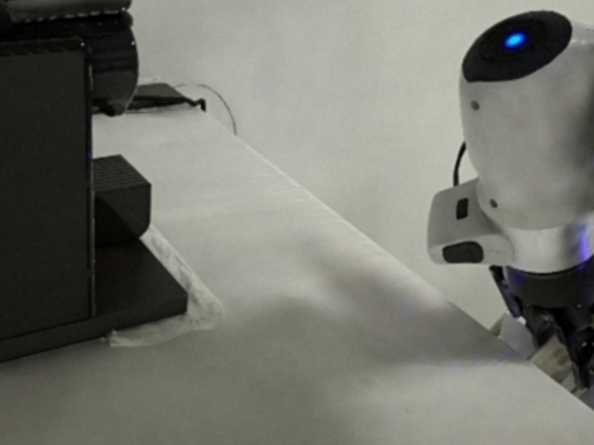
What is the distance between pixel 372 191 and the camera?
155.0 cm

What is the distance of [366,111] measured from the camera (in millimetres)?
1456

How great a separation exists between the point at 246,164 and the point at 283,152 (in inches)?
17.00

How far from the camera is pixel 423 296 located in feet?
2.461

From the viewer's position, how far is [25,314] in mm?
597

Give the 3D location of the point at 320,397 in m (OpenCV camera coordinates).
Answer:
(0.017, 0.127, 0.612)

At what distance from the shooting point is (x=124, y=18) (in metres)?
0.573

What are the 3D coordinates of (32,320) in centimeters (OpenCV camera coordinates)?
(-19.3, 7.1, 60.3)

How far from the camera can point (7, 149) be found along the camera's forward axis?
53.4 centimetres

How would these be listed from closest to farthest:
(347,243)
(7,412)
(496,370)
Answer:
(7,412), (496,370), (347,243)

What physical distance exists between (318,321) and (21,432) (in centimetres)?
25.7

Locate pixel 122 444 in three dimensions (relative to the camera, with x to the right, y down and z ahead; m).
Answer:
(-0.115, 0.146, 0.548)

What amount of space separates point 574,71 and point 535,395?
25.4 centimetres

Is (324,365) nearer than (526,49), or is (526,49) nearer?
(526,49)

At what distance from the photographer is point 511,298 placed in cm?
75.0

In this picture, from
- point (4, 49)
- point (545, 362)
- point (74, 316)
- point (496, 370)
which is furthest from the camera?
point (545, 362)

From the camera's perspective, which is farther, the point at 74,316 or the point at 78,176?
the point at 74,316

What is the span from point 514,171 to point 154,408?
29.4 cm

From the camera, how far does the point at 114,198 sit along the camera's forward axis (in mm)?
709

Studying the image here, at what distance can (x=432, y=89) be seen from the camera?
1.516 metres

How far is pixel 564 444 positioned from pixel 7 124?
43.7 centimetres

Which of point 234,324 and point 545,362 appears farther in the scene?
point 545,362

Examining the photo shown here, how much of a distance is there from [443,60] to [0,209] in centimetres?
109.0
